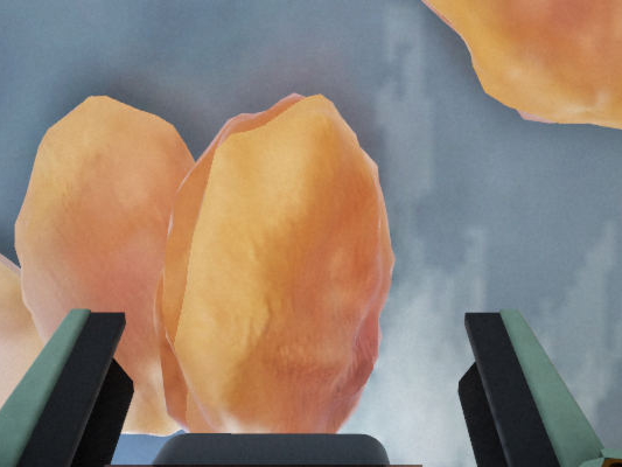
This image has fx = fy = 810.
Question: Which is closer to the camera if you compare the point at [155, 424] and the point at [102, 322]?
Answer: The point at [102, 322].

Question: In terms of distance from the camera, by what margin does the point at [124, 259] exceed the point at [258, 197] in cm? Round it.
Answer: 3 centimetres.

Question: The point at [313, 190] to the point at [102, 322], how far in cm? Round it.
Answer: 5 centimetres.

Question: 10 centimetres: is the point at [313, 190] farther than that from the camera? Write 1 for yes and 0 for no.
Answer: 1

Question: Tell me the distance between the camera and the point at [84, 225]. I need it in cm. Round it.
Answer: 20 centimetres.

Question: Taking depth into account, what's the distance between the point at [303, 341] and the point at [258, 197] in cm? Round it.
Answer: 4 centimetres.

